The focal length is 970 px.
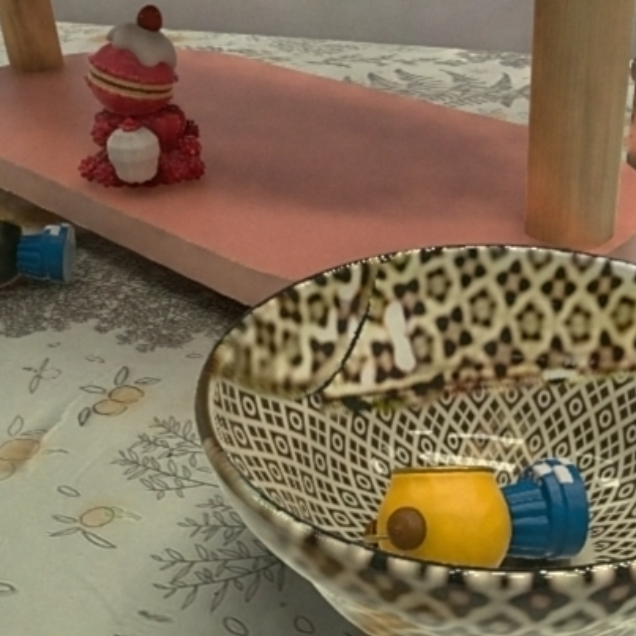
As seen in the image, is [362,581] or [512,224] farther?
[512,224]

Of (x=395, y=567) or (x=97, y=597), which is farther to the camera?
(x=97, y=597)

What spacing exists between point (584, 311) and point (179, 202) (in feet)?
0.600

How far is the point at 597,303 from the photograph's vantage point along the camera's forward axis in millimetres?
241

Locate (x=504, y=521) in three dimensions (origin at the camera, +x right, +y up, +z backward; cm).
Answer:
(4.0, -4.3, -20.2)

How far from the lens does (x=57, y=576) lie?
9.53 inches

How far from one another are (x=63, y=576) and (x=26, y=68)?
1.280 ft

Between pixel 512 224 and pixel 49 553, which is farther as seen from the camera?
pixel 512 224

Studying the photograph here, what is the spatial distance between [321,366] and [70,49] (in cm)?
57.7

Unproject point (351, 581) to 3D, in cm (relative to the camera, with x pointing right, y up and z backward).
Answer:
(0.5, -4.3, -15.6)

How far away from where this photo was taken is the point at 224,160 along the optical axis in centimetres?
41.5

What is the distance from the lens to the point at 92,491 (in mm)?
271

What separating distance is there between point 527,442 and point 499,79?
42.4 cm

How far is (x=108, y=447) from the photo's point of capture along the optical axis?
0.947ft

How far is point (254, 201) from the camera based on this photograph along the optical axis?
1.218 ft

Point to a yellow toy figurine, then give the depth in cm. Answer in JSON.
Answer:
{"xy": [456, 496], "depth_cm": 19.9}

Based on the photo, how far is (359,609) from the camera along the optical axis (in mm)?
173

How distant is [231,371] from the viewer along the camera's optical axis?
0.697 ft
